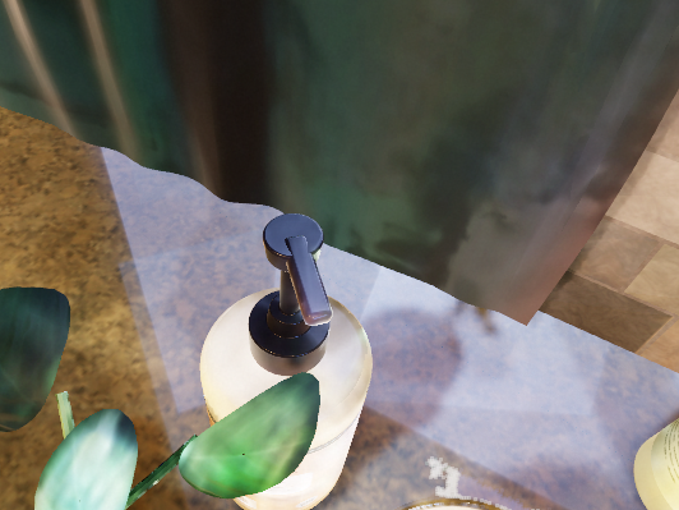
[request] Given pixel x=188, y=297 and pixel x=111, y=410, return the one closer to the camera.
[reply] Pixel x=111, y=410 is in front.
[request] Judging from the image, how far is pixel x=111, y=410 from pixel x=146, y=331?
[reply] Around 7.3 in, point to point.
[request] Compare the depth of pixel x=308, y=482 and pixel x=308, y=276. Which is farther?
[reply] My answer is pixel x=308, y=482.
